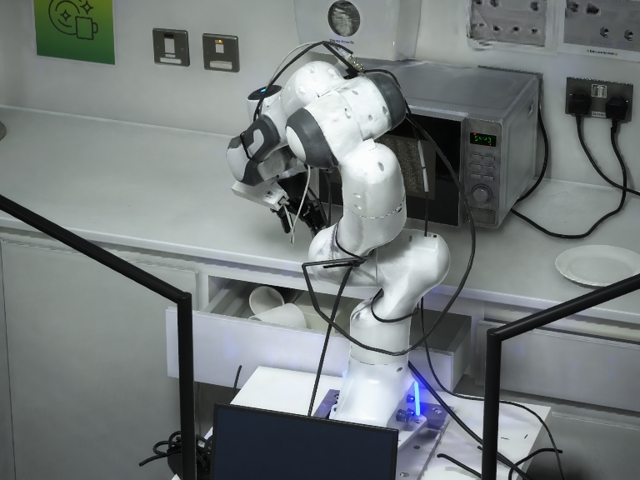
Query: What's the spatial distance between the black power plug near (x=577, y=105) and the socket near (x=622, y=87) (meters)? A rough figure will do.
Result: 0.1 m
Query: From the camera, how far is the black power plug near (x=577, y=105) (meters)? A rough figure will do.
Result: 4.8 m
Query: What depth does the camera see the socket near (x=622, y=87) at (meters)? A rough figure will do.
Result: 4.8 m
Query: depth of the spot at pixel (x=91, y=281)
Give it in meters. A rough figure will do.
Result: 4.8 m
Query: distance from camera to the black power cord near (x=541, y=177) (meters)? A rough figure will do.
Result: 4.9 m
